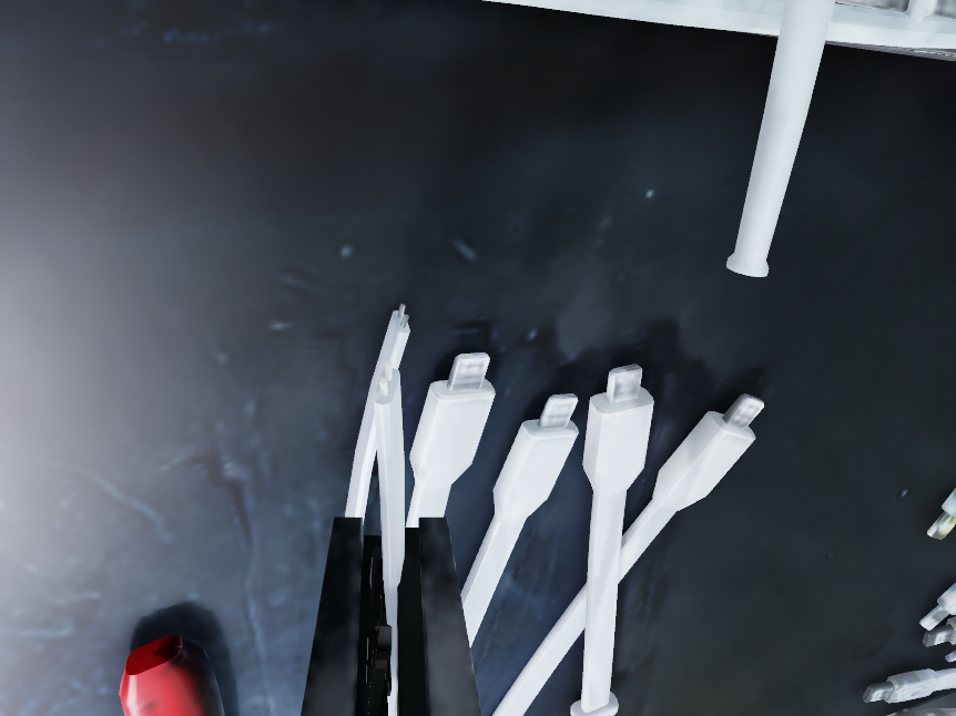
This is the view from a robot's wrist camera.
Distance the end effector must still advance to draw even with the white cable at (x=886, y=692)? I need it in inches.
4.2 inches from the fingertips.
The gripper must shift which way to line up with the white cable at (x=886, y=692), left or right?
Right!
